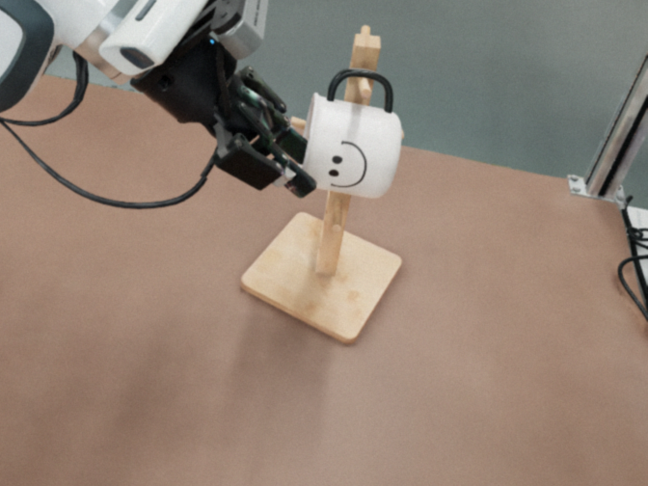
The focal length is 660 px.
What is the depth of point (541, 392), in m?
0.740
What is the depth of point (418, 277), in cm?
86.4
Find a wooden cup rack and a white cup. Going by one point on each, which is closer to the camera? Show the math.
Wooden cup rack: pixel (345, 283), depth ~ 83.0 cm
White cup: pixel (341, 154), depth ~ 61.1 cm
Comparison: 61.1 < 83.0
Closer: white cup
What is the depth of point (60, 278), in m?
0.813
